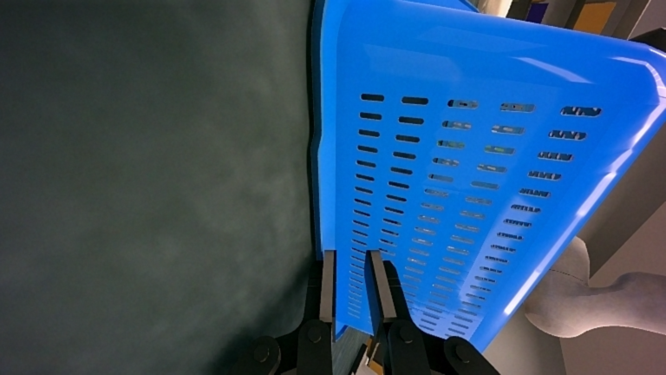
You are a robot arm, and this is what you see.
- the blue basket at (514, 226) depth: 3.7 inches
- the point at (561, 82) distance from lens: 2.7 inches
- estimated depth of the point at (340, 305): 7.0 inches
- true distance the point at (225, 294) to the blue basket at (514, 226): 4.5 inches
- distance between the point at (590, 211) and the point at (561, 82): 2.0 inches
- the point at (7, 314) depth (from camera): 1.5 inches
